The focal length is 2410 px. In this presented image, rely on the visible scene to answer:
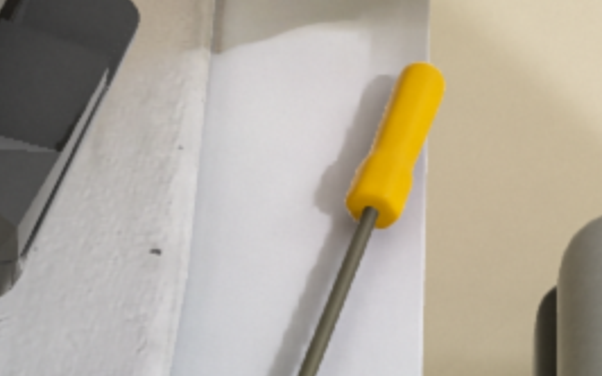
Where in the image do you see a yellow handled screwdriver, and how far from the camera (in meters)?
(383, 193), 0.649 meters

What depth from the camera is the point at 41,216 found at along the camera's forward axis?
383mm

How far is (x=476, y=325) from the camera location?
157.0 centimetres

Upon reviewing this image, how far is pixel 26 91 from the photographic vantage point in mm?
393

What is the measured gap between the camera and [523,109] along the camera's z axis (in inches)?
66.82

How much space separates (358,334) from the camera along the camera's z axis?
0.637 metres

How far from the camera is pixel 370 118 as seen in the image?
0.688 meters

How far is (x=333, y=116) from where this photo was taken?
2.258 ft

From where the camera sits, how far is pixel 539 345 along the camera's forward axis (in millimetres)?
1450

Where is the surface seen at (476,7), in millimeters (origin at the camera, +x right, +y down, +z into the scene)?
(128, -132, 1763)

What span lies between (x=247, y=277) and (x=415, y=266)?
4.6 centimetres

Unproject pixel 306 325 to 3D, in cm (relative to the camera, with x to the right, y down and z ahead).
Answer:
(0.2, 3.6, 63.9)
